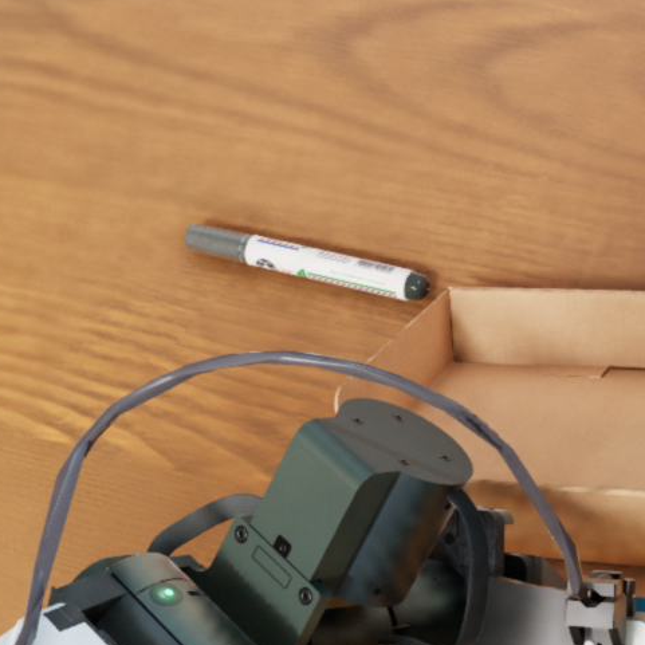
* **the white marker at column 288, row 258 observed depth:** 48.6 in
* **farther from camera (point column 429, row 0 vs point column 95, row 644):** point column 429, row 0
* **distance from camera to point column 156, row 101:** 52.3 in
* **distance from camera to point column 593, row 40:** 48.7 in
